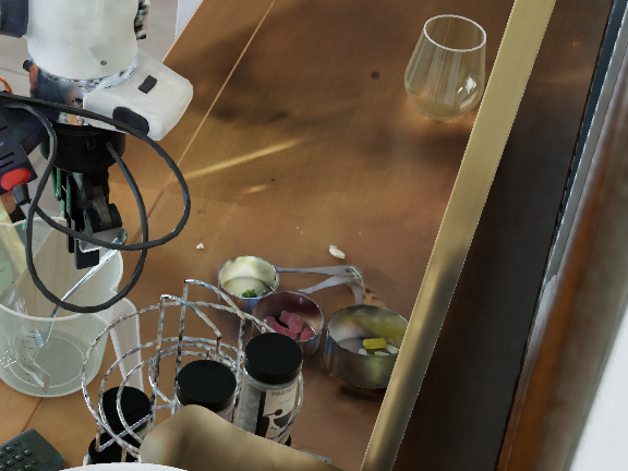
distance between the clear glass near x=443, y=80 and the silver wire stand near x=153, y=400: 68 cm
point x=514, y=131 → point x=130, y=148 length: 45 cm
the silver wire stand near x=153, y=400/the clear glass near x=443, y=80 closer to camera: the silver wire stand
